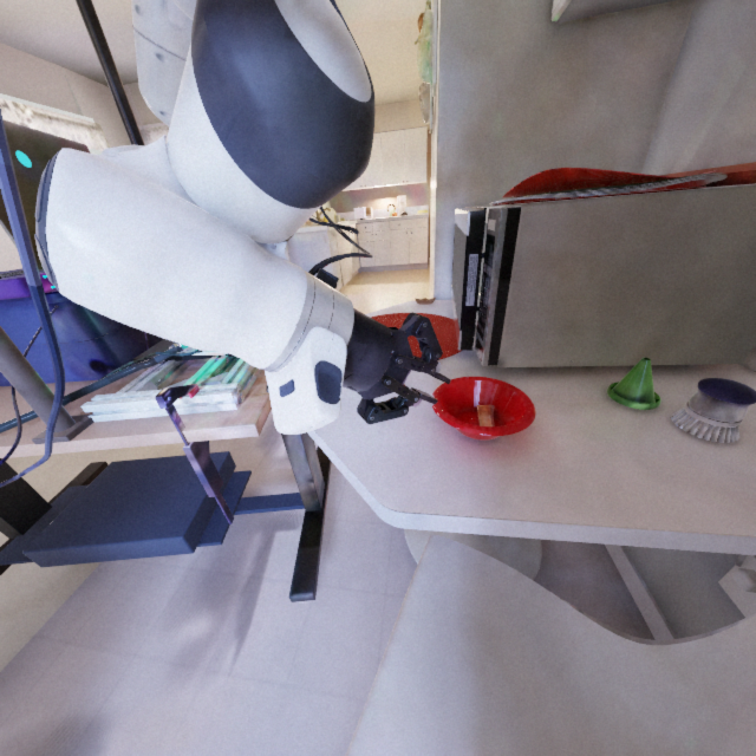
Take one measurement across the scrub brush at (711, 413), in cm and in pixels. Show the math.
Real span ≈ 8.9 cm
Edge pixels: (700, 438), (727, 379)
Apparent span = √((727 - 700)² + (438 - 379)²) = 65 px
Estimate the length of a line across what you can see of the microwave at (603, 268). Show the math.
Real span ≈ 29.0 cm
Edge pixels: (602, 197), (605, 365)
Apparent span = √((605 - 602)² + (365 - 197)²) = 168 px
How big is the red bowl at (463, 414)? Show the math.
Real span ≈ 14.3 cm
Edge pixels: (433, 408), (535, 408)
Apparent span = 535 - 433 = 102 px
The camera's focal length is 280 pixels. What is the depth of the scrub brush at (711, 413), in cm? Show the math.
Depth = focal length · real span / apparent span = 280 · 8.9 / 65 = 38.3 cm
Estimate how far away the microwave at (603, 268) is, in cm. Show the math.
Depth = focal length · real span / apparent span = 280 · 29.0 / 168 = 48.3 cm
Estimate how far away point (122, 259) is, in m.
0.141
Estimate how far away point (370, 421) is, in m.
0.318
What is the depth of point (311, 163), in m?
0.150
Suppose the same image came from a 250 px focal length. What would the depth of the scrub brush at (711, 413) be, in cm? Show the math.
Depth = focal length · real span / apparent span = 250 · 8.9 / 65 = 34.2 cm
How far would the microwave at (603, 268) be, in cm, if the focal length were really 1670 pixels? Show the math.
Depth = focal length · real span / apparent span = 1670 · 29.0 / 168 = 288.3 cm
